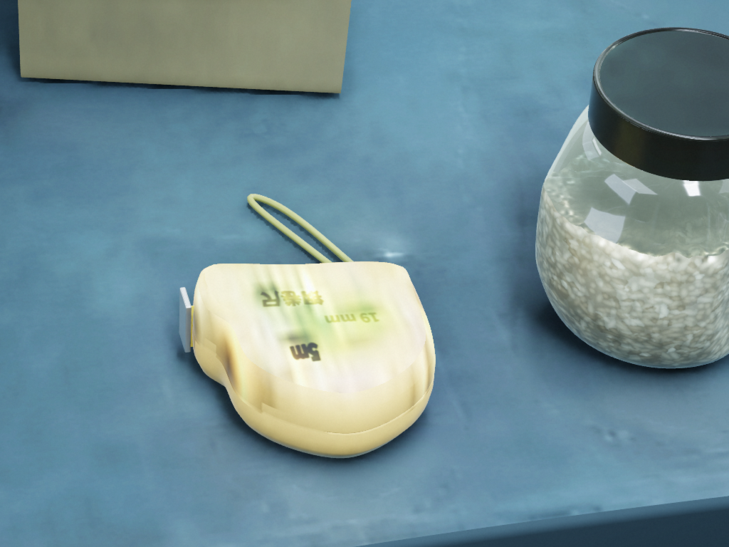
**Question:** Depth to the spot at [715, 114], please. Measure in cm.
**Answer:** 89.7

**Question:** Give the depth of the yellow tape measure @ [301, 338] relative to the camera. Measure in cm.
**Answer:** 90.0

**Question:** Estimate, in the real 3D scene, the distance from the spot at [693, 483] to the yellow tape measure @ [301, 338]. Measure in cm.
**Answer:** 13.8

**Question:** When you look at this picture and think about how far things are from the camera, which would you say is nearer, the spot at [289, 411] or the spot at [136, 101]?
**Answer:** spot at [289, 411]

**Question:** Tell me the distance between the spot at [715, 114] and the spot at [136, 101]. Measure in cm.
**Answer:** 25.7

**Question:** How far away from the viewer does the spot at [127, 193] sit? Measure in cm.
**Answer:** 101.0

